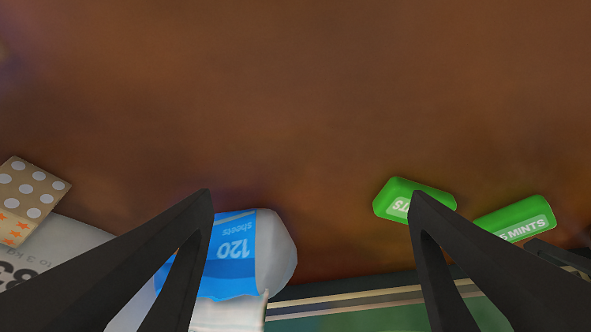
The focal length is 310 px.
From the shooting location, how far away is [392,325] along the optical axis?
397 mm

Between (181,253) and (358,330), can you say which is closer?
(181,253)

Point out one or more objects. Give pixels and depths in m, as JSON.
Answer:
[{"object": "tan puzzle cube", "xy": [8, 206], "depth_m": 0.301}]

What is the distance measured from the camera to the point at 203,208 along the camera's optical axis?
0.368 feet

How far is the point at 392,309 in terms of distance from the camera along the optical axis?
408 mm

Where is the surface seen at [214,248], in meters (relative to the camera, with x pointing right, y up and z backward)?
(-0.083, -0.087, -0.344)

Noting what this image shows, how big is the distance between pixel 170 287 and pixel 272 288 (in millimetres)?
244

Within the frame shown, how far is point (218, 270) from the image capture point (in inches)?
12.79

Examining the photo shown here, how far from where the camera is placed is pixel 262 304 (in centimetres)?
31.3

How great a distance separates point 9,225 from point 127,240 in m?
0.318

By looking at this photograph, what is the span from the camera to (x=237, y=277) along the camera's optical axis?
1.059 ft

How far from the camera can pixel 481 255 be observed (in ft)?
0.229

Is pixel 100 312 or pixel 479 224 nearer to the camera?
pixel 100 312

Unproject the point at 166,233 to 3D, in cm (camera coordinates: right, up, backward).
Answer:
(-3.3, -1.7, -8.6)

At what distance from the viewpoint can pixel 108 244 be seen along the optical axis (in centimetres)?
7.6

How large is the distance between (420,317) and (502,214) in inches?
6.54

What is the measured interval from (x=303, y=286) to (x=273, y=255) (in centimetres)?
15.9

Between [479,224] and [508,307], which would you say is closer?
[508,307]
